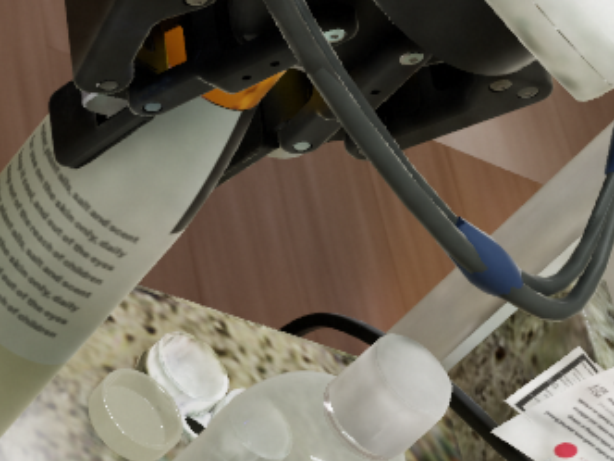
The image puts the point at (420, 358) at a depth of 624 mm.
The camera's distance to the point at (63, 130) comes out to 595 mm.
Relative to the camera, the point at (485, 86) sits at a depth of 579 mm.
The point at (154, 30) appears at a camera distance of 566 mm.
